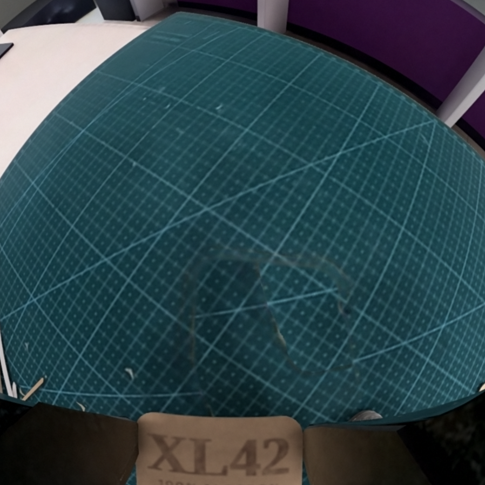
**Question:** Tell the distance of the fingers tips to the long white offcut at x=4, y=362. I need it in centimeters. No need to be exact.
**Answer:** 15cm.

